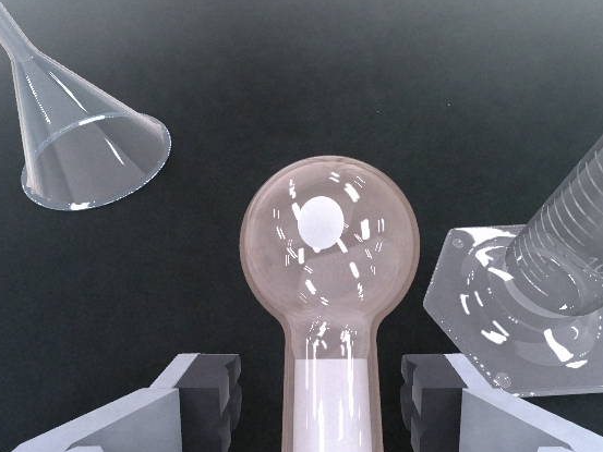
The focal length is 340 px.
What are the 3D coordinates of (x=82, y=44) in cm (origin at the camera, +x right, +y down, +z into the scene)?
(-14.0, -11.7, 22.8)

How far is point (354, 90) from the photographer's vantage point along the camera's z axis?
7.19 inches

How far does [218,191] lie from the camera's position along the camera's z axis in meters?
0.15

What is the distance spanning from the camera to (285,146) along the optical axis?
0.16 m

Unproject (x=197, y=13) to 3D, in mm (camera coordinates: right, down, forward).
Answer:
(-73, -152, 246)

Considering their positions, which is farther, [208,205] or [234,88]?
[234,88]

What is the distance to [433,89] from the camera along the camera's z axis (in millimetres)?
179

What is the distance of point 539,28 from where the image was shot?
0.21 m

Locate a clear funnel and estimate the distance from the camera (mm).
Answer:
(76, 144), 136 mm

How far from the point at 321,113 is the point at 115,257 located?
11.4 cm

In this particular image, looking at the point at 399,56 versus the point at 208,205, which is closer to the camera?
the point at 208,205

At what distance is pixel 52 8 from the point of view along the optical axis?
0.26 m

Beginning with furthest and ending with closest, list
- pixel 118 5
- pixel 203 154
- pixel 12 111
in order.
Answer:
1. pixel 118 5
2. pixel 12 111
3. pixel 203 154

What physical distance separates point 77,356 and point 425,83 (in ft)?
0.65

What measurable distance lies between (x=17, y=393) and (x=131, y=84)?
0.16 metres

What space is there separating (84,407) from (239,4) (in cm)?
26.4

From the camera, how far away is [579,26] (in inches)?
8.30

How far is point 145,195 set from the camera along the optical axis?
0.483ft

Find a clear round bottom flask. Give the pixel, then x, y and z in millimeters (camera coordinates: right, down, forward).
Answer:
(364, 235), at (14, 2, 73)
